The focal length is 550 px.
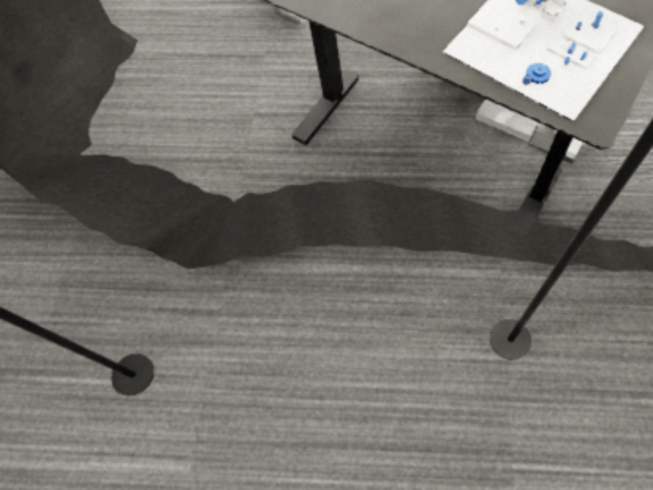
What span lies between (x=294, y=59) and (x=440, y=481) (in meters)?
1.807

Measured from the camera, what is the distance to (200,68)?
8.136 feet

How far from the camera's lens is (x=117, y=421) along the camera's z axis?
1865 mm

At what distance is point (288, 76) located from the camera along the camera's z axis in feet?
7.889

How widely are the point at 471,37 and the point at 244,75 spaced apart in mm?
1283

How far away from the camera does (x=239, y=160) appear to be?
2.246 m

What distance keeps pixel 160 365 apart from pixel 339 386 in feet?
2.009

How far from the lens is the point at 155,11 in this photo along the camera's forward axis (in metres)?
2.663

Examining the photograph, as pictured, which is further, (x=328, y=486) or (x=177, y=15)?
(x=177, y=15)

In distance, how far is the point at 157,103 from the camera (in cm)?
242.1

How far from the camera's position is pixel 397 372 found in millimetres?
1809

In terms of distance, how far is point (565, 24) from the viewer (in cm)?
139.1

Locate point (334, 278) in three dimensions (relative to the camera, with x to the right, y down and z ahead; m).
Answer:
(0.032, 0.122, 1.978)

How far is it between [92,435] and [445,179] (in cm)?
150.7

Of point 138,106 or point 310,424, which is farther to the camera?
point 138,106

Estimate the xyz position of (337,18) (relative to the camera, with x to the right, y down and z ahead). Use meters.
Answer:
(0.032, -0.625, 1.498)

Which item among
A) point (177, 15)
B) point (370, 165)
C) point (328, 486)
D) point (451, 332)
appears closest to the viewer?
point (328, 486)
